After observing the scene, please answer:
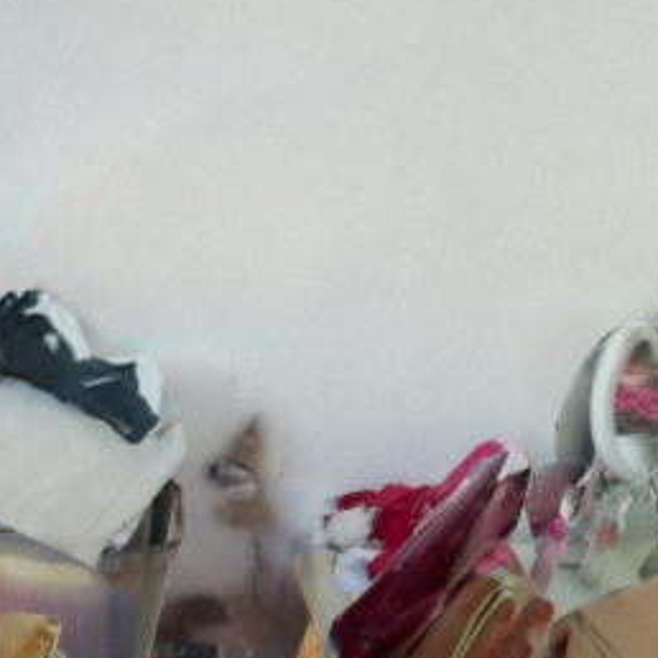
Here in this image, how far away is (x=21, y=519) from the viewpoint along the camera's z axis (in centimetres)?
49.7

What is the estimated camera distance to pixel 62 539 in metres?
0.506

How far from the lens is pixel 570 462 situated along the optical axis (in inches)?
28.12

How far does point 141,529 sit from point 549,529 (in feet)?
1.301

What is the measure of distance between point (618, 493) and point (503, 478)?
0.701 feet

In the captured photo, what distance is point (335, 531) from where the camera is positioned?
71.5 centimetres

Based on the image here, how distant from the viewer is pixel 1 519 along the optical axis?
1.607ft

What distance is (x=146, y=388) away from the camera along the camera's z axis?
1.904ft

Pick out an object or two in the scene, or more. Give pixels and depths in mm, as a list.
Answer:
- oval mirror (618,411): 695 mm
- cream cloth (1,457): 512 mm

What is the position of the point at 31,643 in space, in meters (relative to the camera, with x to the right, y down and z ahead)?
(-0.178, 0.201, 0.407)

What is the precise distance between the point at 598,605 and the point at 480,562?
135 mm

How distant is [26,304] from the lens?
1.976ft

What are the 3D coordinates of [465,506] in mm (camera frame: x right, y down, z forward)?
(122, 155, 631)

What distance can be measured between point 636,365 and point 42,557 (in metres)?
0.552

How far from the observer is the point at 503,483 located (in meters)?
0.669
